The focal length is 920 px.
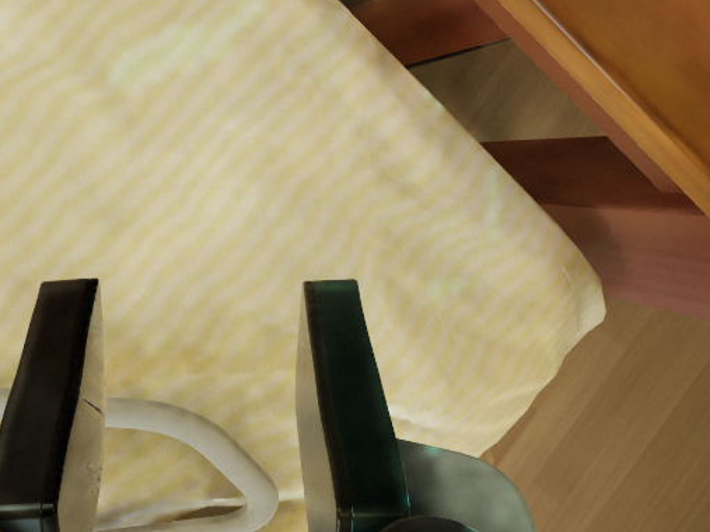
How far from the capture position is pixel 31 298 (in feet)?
0.966

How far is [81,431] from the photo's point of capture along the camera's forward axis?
0.305 ft

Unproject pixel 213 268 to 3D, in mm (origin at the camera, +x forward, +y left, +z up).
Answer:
(311, 49, -1)

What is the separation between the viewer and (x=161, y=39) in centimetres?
30.3

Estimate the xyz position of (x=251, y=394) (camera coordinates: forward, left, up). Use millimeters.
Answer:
(309, 35, -43)

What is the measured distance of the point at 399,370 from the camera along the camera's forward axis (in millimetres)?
331

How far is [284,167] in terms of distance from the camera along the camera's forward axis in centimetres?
32.0

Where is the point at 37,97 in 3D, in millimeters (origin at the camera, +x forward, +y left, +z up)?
(285, 103, 55)

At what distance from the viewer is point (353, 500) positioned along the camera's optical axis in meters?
0.086

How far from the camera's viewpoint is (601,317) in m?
0.407

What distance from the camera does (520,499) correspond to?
0.300 feet

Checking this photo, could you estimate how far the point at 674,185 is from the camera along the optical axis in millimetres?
330
